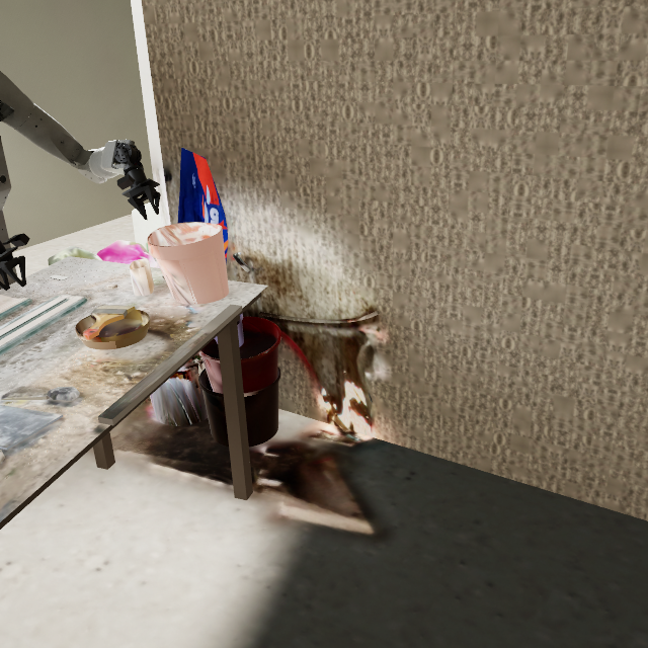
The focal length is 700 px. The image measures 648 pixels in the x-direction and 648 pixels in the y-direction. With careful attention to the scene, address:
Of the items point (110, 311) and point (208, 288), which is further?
point (208, 288)

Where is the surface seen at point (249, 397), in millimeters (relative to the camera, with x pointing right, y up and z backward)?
(-288, -284, -2695)

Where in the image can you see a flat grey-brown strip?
[203,335]

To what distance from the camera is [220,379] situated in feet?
8.79

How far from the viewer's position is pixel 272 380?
2761 millimetres

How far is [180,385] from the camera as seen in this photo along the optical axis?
9.399 ft

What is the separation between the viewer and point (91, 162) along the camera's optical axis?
2390mm

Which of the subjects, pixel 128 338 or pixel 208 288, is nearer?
pixel 128 338

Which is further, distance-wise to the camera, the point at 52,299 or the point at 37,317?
the point at 52,299

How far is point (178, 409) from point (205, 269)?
1.01m

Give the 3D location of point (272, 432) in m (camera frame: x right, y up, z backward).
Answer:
(-0.209, -0.445, -2.851)

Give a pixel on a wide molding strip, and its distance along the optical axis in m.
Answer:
[8, 309], 2.116 m

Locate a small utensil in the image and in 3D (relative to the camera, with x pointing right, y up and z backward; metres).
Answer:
(38, 395), at (-0.665, -0.167, -1.626)

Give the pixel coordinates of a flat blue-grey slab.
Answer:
(23, 421)

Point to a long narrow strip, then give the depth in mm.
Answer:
(56, 306), 2142 mm

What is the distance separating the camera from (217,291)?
2.15 m

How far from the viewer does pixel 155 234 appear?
217.7 centimetres

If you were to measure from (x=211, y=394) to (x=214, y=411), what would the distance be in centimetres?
8.1

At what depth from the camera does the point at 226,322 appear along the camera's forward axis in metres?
1.98

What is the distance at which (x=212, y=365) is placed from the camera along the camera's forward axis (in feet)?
8.71

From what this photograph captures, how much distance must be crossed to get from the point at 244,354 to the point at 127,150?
3.033 feet

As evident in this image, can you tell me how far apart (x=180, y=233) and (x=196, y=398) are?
2.983 feet

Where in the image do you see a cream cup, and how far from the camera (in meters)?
[142,274], 2.200 meters
